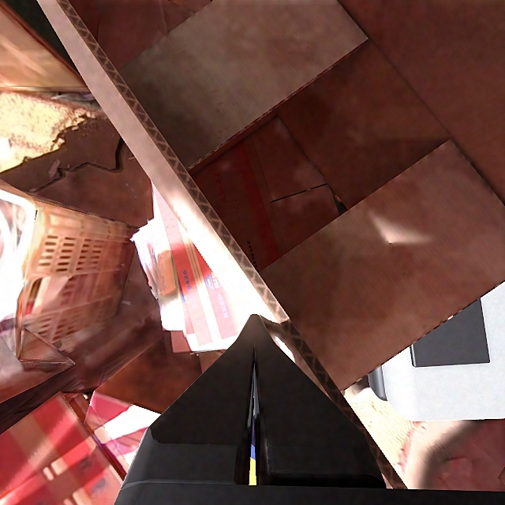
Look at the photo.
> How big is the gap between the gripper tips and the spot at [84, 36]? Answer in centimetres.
~15.2 cm
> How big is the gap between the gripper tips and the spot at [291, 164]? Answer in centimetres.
~44.5 cm
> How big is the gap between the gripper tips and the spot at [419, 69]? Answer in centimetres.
~26.6 cm
